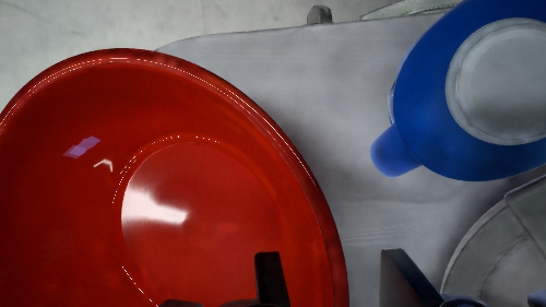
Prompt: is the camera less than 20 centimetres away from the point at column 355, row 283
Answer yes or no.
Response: no

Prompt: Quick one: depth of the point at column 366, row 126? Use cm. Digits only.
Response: 23.1

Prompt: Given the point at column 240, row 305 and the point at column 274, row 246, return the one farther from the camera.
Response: point at column 274, row 246

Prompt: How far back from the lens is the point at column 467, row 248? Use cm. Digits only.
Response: 21.3

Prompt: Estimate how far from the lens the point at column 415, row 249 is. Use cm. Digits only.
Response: 23.1

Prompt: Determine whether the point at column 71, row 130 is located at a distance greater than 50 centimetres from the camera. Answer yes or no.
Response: no

